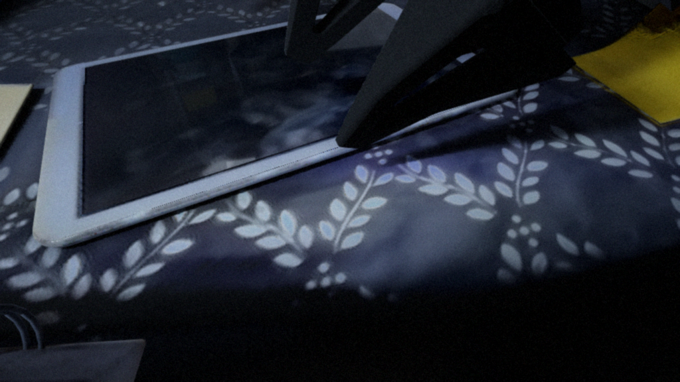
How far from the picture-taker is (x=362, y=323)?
121 mm

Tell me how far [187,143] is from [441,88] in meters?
0.123

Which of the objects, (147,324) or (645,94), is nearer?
(147,324)

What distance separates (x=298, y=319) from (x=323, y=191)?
0.061 m

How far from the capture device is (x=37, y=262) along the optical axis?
13.9cm

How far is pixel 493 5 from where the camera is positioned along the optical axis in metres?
0.072

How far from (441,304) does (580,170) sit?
10.4 cm

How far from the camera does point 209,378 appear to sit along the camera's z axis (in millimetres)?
110

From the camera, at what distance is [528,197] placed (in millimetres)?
160

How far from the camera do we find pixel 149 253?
142mm

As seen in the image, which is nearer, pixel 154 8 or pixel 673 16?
pixel 673 16

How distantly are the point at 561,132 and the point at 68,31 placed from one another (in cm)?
36.6

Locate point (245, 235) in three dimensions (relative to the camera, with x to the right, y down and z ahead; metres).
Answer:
(-0.039, 0.018, 0.148)

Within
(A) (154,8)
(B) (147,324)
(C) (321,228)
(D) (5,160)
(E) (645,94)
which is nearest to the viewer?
(B) (147,324)

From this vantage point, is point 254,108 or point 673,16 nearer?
point 254,108

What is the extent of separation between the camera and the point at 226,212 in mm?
157

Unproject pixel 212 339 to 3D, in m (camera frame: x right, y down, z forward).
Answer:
(-0.043, 0.050, 0.118)

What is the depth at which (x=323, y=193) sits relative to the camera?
164mm

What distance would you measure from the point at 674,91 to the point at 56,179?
13.05 inches

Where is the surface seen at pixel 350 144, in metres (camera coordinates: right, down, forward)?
(0.004, -0.018, 0.138)

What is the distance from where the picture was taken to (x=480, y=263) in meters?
0.137

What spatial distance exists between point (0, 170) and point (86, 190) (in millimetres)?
62

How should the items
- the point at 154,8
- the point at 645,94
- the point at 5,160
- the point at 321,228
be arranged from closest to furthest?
1. the point at 321,228
2. the point at 5,160
3. the point at 645,94
4. the point at 154,8
